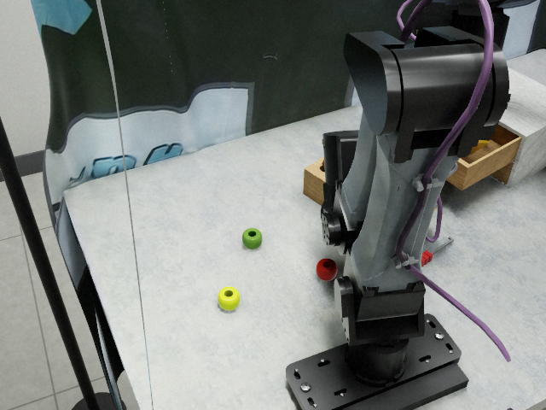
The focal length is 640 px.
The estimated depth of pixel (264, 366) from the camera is 75cm.
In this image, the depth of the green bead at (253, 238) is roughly 88cm.
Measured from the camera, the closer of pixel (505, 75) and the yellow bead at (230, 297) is pixel (505, 75).
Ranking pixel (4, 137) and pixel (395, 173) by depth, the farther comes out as pixel (4, 137).
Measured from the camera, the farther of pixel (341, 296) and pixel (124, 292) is pixel (124, 292).
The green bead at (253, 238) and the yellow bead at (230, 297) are 11cm apart.
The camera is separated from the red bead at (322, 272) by 84cm.
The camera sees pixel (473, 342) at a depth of 78cm.
